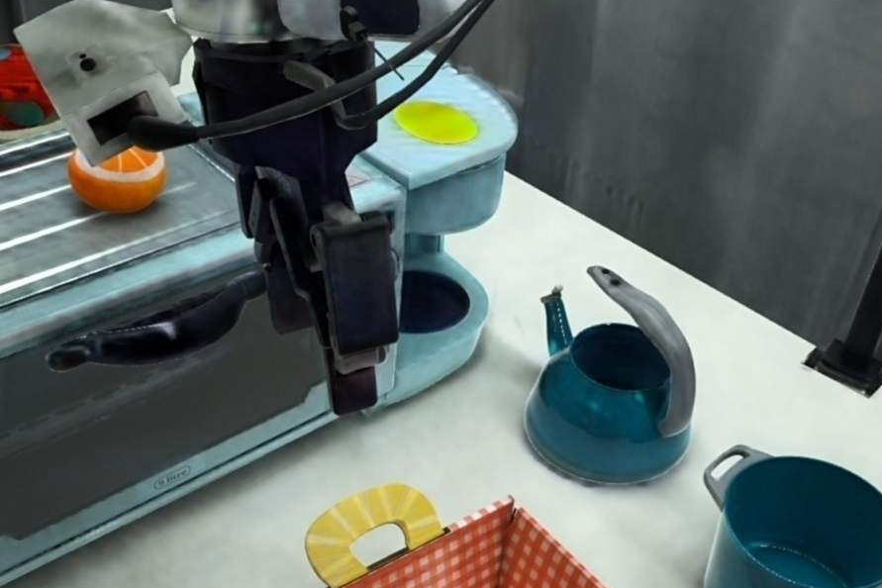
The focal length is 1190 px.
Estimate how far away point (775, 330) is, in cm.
102.9
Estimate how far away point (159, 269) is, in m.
0.666
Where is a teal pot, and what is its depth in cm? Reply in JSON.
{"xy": [819, 549], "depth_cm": 81.6}
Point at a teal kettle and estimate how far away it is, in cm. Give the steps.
Position in the image: (628, 432)
Edge pixels: (599, 482), (628, 282)
Apparent span = √((628 − 599)² + (482 − 282)²) = 202 px
Real span ≈ 14.5 cm
Distance from the camera = focal length × real span / apparent span = 1190 × 14.5 / 202 = 85.4 cm
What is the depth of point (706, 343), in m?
1.005
